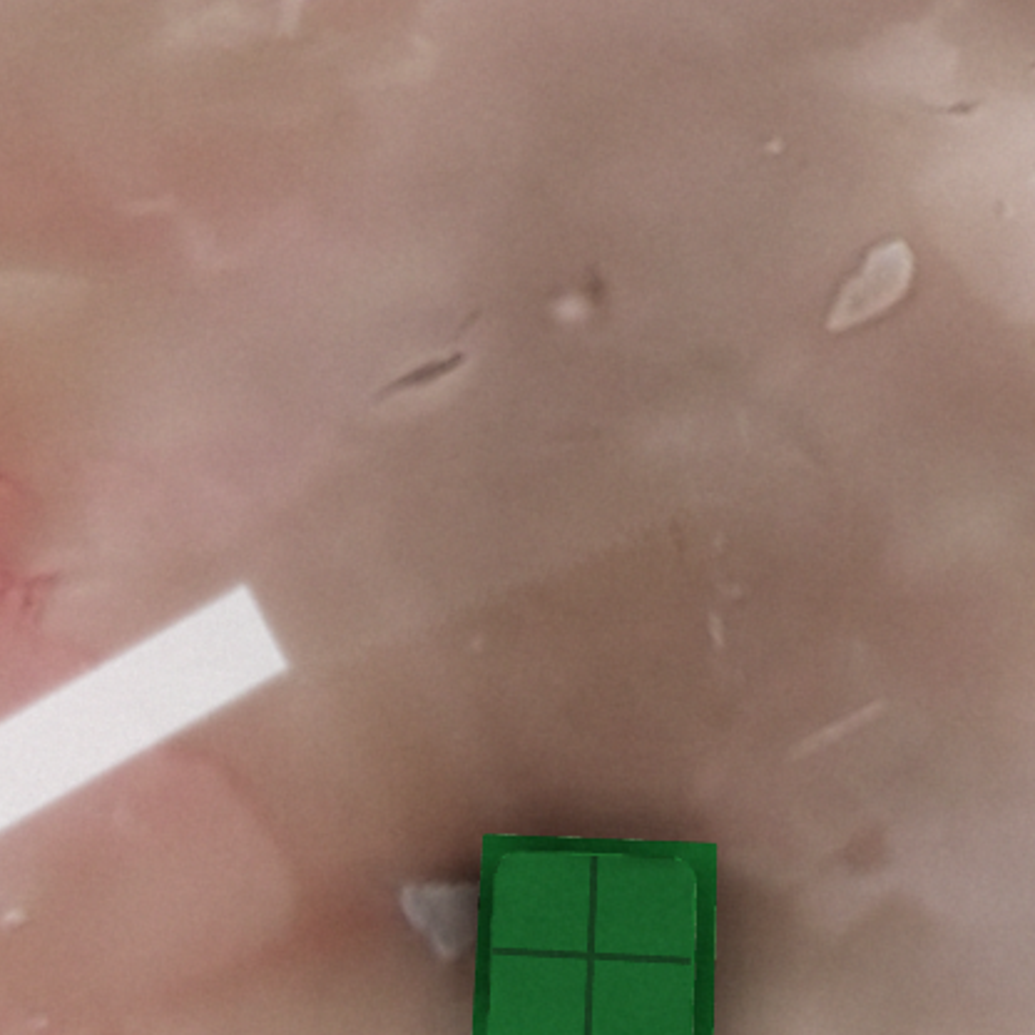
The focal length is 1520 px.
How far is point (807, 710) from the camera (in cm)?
22.4
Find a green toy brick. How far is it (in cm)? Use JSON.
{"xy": [608, 993], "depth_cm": 19.5}
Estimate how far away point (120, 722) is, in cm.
23.9
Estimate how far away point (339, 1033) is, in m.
0.22
